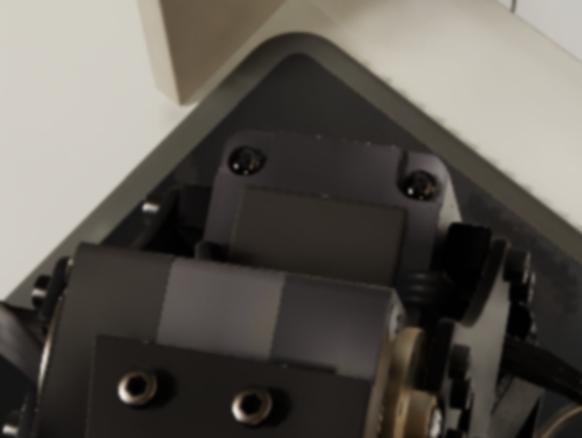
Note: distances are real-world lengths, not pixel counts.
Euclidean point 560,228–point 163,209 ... 25 centimetres
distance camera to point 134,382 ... 21 centimetres
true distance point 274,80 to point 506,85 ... 6 centimetres
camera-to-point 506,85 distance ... 53 centimetres
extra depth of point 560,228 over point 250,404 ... 30 centimetres
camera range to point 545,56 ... 53 centimetres
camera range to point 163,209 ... 27 centimetres
